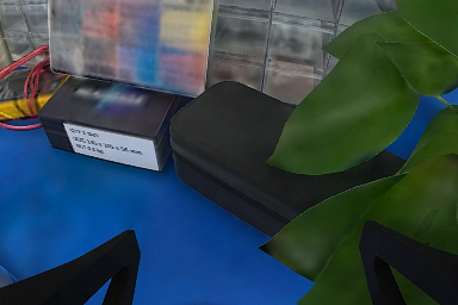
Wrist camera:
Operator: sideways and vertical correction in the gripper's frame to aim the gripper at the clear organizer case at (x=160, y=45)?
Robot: Go 7.7 cm left and 5.5 cm up.
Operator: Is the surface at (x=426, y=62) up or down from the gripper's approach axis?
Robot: You'd move up.
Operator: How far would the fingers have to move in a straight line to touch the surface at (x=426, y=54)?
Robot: About 12.8 cm from the surface at (x=426, y=54).
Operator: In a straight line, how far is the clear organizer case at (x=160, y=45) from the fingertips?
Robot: 21.2 cm, roughly.
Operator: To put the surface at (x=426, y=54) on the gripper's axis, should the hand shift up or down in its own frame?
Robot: It's up.
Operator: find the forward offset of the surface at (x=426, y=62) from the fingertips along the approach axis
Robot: 5.3 cm from the fingertips.
